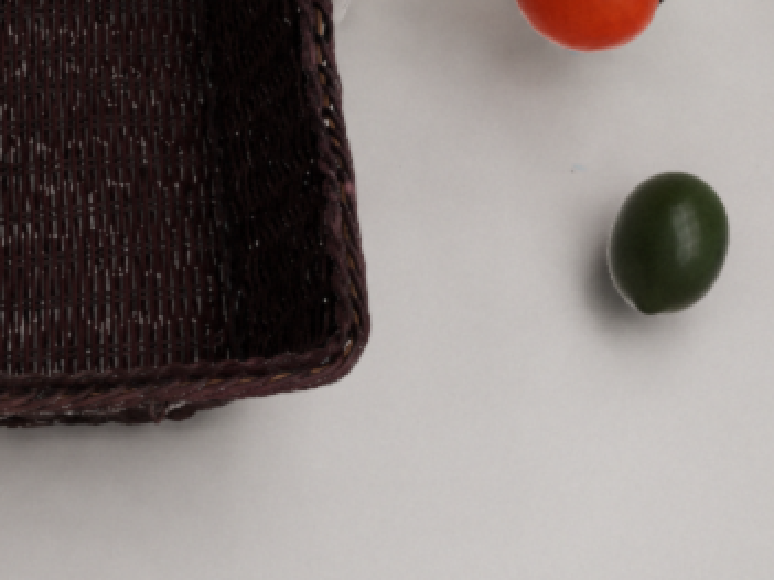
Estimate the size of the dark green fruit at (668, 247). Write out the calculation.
Actual span ≈ 7.0 cm
Edges: (668, 172), (668, 314)
Span in pixels = 314 - 172 = 142 px
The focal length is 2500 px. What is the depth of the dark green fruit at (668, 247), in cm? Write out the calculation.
Depth = focal length * actual span / span in pixels = 2500 * 7.0 / 142 = 123.2 cm
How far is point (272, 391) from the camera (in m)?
1.043
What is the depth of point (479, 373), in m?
1.193
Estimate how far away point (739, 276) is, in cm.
127.0
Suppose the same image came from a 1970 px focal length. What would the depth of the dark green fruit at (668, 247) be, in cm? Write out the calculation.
Depth = focal length * actual span / span in pixels = 1970 * 7.0 / 142 = 97.1 cm
